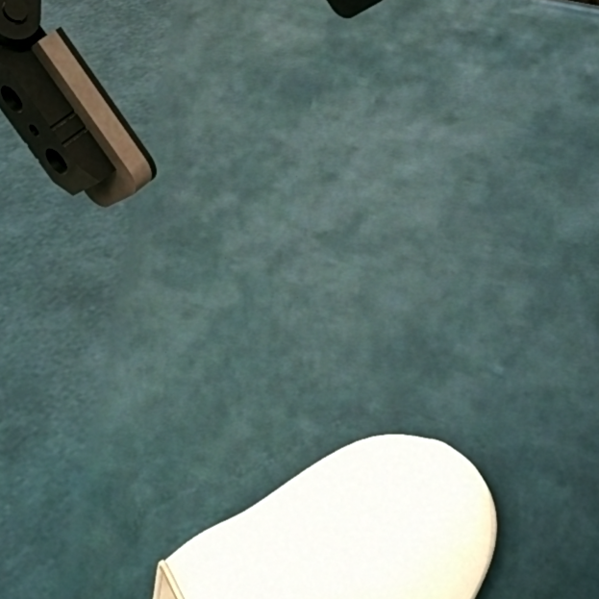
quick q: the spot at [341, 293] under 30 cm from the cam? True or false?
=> False
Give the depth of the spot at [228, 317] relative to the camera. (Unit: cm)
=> 65.8
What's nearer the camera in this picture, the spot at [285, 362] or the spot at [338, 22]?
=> spot at [285, 362]
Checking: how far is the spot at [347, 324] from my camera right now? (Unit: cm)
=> 64.2
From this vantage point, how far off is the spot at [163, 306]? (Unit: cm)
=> 67.2
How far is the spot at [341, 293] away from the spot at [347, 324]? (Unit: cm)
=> 2.4
